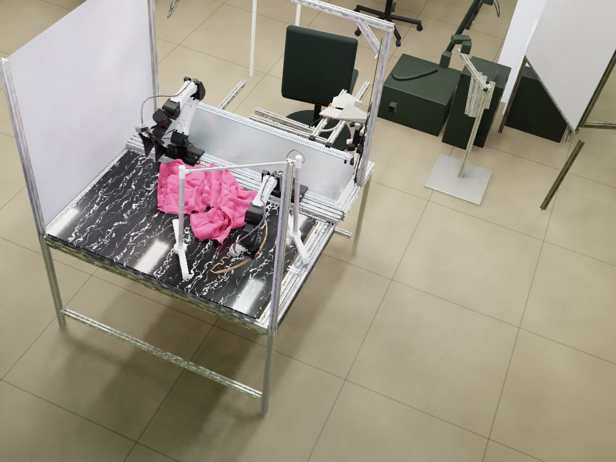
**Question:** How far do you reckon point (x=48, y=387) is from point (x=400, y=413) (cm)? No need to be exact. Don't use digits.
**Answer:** One hundred eighty-two centimetres.

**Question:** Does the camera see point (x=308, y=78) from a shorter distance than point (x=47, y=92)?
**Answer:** No.

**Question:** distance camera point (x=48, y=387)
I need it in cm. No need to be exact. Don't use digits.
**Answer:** Three hundred eighty-four centimetres.

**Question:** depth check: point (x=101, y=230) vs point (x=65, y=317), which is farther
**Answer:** Point (x=65, y=317).

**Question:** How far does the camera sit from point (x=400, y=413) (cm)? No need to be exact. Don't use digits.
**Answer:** Three hundred ninety-three centimetres.

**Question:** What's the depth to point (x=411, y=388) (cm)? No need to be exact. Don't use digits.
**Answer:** Four hundred five centimetres.

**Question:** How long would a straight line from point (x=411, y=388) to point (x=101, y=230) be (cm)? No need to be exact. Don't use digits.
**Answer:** One hundred eighty-three centimetres.

